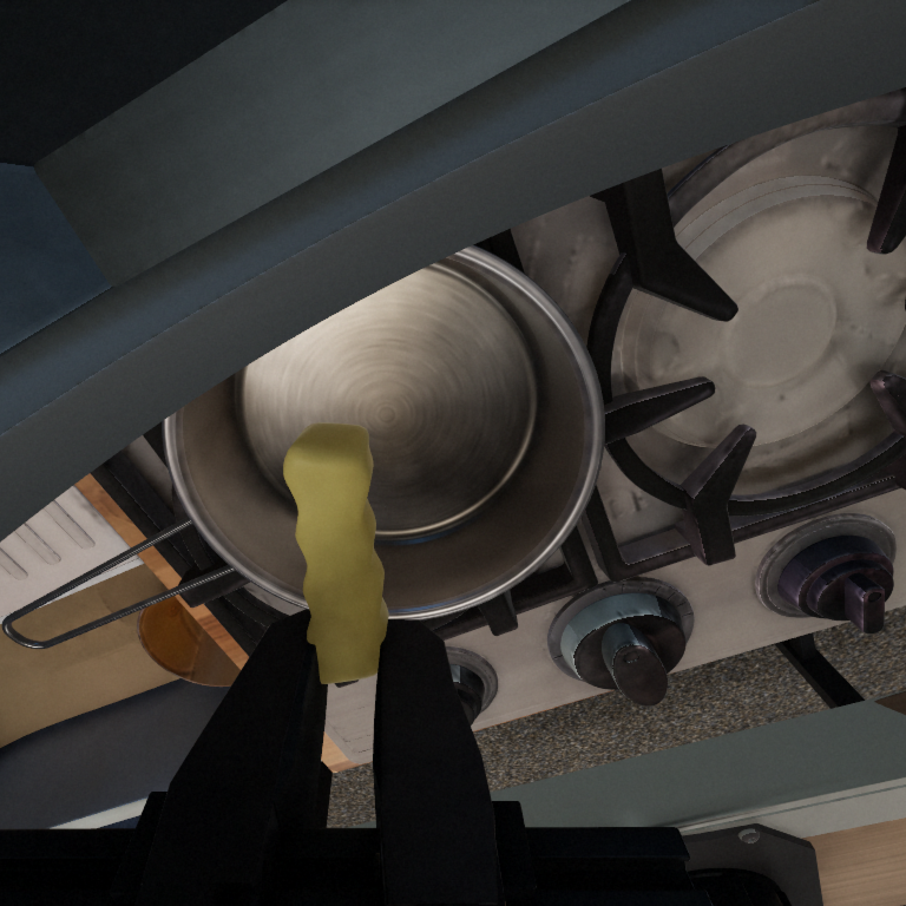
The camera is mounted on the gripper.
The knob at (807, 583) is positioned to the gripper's right.
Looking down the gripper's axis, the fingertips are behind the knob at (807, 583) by 0.060 m.
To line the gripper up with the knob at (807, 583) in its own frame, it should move 0.158 m to the right and 0.039 m down.
